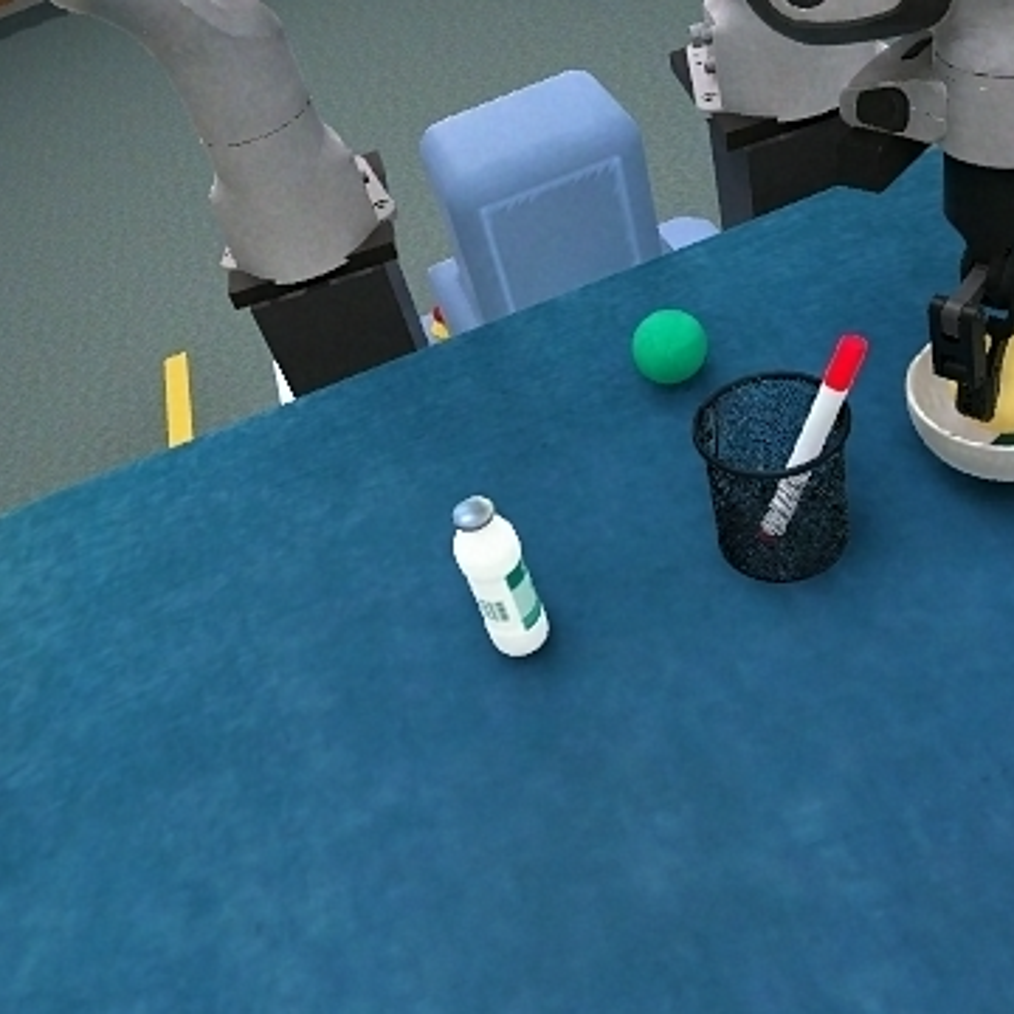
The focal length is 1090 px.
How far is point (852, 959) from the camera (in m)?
0.513
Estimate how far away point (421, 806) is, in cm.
63.3
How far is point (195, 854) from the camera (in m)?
0.653
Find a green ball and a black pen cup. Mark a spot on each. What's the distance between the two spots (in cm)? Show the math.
Green ball: at (674, 347), depth ≈ 79.0 cm
Black pen cup: at (806, 556), depth ≈ 65.6 cm
Gap across the image ≈ 15.5 cm
Depth gap = 79.0 - 65.6 = 13.4 cm
Straight-line distance = √(gap across the image² + depth gap²) = √(15.5² + 13.4²) = 20.5 cm
